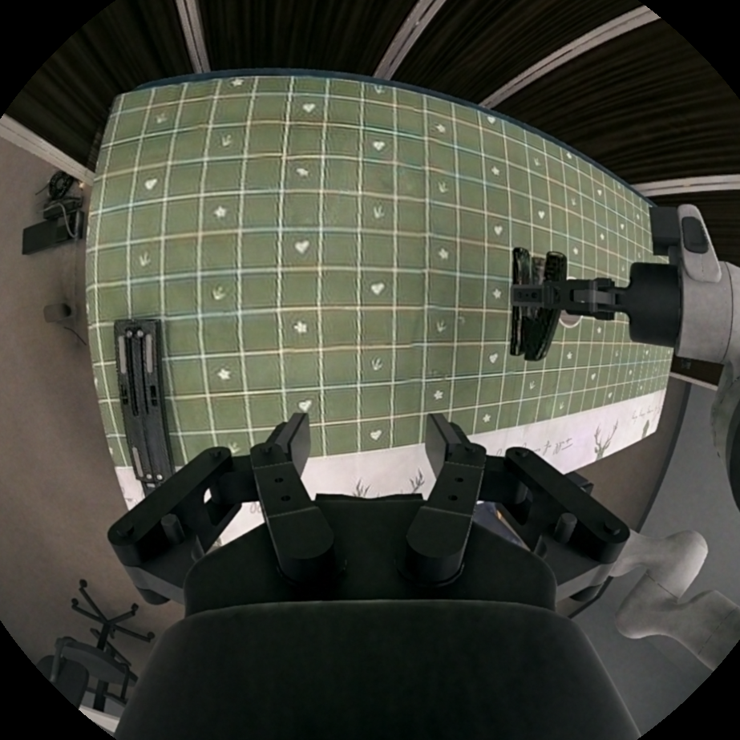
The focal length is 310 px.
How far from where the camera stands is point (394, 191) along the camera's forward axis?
14.02 inches

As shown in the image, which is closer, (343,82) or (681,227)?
(681,227)

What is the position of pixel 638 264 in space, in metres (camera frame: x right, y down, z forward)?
(0.231, -0.091, 0.187)

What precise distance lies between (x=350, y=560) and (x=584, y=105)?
4.438ft

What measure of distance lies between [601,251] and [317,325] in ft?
1.884

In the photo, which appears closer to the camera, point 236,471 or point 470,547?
point 470,547

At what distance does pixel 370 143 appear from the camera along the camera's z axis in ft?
1.087

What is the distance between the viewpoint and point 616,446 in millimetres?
644

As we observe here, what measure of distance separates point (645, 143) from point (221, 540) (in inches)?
61.52

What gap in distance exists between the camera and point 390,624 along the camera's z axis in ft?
0.070

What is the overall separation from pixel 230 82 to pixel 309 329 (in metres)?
0.366

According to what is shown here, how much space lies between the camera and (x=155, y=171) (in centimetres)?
26.8

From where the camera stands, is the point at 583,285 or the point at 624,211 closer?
the point at 583,285

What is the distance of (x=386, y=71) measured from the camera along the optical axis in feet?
1.934

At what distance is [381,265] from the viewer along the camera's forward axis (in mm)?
376

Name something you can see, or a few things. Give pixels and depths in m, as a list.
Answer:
- long black rail [147,453]: 0.330 m
- computer case [54,229]: 0.666 m

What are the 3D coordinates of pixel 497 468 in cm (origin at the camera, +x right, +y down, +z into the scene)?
(4.6, 3.6, 10.2)

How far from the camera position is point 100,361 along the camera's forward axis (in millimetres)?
301
